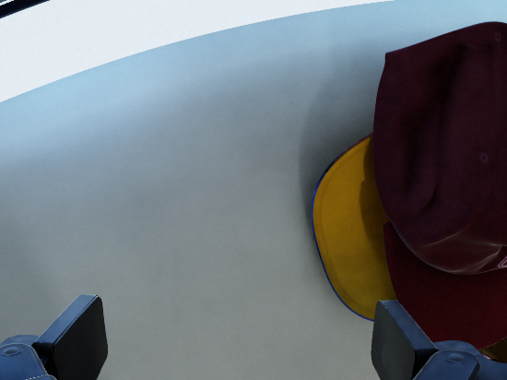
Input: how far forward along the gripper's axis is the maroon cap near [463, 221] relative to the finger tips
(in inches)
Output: 3.1 in
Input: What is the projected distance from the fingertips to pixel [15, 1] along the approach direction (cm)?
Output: 9.7 cm
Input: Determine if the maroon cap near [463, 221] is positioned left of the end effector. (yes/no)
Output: No
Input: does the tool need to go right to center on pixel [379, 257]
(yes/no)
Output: Yes
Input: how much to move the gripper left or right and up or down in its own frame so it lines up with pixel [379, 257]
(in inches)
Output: 4.0 in right and 1.2 in down
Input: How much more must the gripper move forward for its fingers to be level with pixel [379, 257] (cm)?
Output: 19.1 cm
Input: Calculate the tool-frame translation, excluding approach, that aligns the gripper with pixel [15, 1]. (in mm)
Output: 149 mm left and 157 mm up
